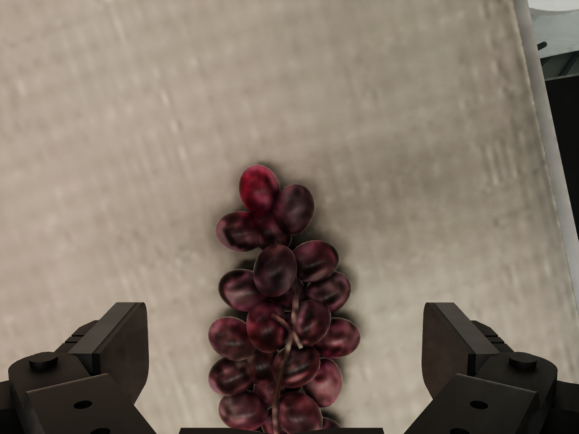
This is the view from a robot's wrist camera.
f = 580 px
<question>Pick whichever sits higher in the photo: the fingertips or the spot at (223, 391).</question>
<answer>In the photo, the fingertips appear higher than the spot at (223, 391).</answer>
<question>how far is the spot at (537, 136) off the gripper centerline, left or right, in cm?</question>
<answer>The lateral move that lines the hand up with the spot at (537, 136) is 10.4 cm right.</answer>
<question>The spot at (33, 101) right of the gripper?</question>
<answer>No</answer>
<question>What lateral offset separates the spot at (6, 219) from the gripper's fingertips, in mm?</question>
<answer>Measured left/right from the fingertips, the spot at (6, 219) sits 119 mm left.</answer>
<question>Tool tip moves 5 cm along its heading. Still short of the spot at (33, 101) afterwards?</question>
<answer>Yes</answer>
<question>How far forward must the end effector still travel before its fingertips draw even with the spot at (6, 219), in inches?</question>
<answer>The spot at (6, 219) lies ahead of the gripper tips, along the gripper axis, by 3.8 in.</answer>
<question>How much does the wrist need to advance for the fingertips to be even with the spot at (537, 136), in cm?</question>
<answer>The forward distance from the fingertips along the gripper's pointing direction to the spot at (537, 136) is 9.6 cm.</answer>
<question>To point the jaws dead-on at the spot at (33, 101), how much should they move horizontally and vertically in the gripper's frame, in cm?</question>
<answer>To center the spot at (33, 101) on the tool axis, the gripper moves 10.4 cm left and 6.5 cm up.</answer>
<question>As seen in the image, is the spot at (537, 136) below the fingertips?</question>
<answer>No.</answer>
